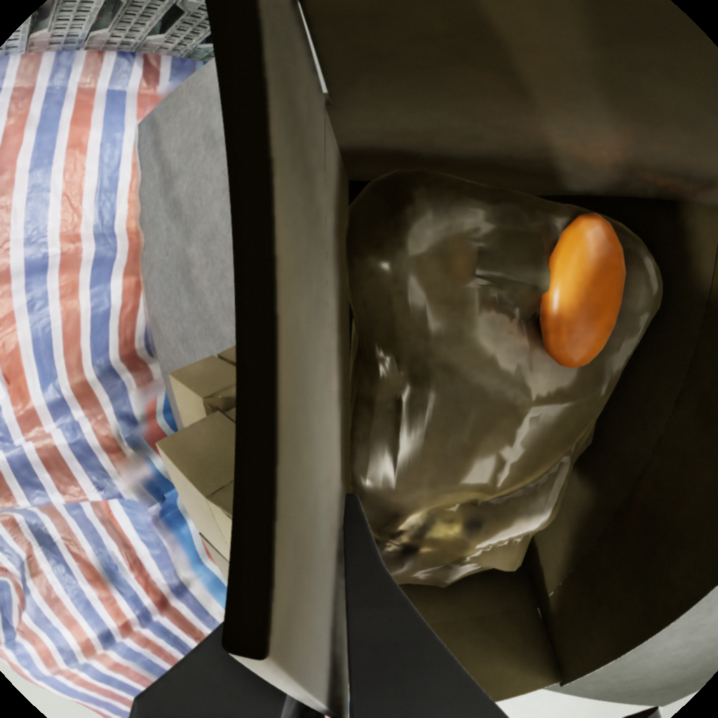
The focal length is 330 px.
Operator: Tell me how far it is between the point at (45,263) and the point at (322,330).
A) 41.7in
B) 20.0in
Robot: A)
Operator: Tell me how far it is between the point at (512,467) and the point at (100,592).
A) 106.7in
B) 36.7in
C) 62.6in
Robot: C)
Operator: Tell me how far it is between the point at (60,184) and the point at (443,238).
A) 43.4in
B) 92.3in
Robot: A)
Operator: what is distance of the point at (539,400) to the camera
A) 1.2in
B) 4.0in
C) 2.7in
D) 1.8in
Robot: C)
